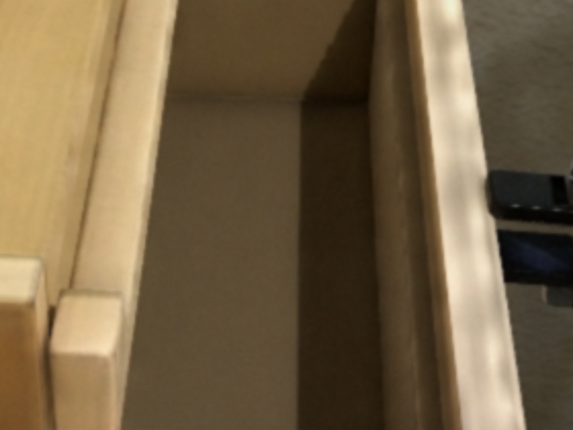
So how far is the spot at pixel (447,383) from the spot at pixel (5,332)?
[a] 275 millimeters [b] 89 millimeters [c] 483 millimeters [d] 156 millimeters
[d]
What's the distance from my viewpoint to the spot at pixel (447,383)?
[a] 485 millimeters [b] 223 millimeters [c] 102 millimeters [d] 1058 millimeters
[a]
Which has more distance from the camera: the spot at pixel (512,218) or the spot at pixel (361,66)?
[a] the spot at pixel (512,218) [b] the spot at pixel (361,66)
[b]
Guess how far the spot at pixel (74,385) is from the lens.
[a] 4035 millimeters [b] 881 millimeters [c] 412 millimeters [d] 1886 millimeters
[c]
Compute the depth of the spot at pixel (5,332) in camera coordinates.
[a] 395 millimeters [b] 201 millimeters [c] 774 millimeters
[a]
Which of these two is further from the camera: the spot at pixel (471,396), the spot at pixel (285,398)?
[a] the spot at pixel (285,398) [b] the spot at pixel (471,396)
[a]
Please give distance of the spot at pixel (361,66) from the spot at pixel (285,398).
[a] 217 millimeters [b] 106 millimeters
[a]
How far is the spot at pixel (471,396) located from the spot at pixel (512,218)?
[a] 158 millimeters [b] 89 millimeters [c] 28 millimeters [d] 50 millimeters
[b]
